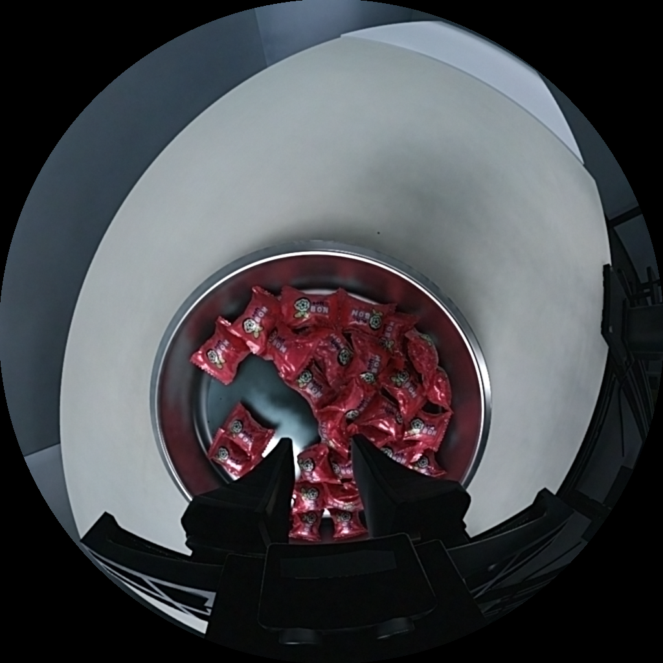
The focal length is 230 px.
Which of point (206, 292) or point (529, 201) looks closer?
point (206, 292)

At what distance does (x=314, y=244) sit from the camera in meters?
0.124

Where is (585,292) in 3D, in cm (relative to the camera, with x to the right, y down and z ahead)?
(33.1, -5.0, 16.1)

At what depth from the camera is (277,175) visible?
0.546 ft

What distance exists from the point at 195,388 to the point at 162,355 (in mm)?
42

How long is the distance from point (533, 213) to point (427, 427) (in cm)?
26.4

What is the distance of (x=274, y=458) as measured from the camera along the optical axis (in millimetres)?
83

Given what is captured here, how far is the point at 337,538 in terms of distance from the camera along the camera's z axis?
0.129 metres

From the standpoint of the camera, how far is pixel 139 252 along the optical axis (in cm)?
16.3

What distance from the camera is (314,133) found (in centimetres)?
17.0

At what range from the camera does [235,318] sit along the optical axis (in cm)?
15.3

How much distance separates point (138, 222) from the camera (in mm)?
165

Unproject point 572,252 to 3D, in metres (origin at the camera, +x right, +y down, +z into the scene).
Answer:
(0.313, -0.103, 0.165)

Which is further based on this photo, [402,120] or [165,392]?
[402,120]

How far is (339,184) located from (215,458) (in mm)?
238

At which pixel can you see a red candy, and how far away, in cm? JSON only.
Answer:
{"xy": [328, 433], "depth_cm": 13.4}

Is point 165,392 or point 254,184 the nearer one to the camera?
point 165,392

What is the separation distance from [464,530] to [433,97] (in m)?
0.430
